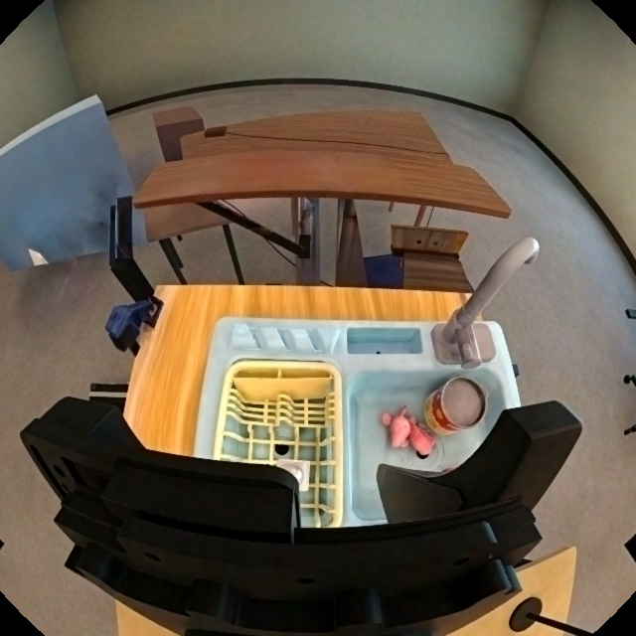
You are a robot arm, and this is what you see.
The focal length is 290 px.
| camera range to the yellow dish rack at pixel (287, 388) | 32 cm. |
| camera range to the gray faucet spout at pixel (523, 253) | 21 cm. |
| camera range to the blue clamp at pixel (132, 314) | 37 cm. |
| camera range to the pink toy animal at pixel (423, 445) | 31 cm. |
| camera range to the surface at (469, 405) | 31 cm. |
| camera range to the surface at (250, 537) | 3 cm. |
